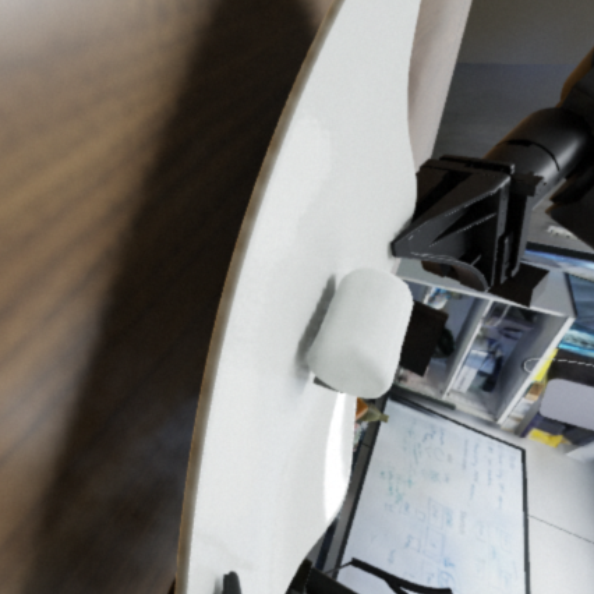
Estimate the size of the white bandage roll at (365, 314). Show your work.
Physical size ≈ 5.4 cm
Opposite edges: (342, 392), (380, 269)
Apparent size = √((380 − 342)² + (392 − 269)²) = 129 px
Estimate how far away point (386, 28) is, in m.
0.097
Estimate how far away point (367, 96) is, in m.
0.116
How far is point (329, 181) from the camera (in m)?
0.121
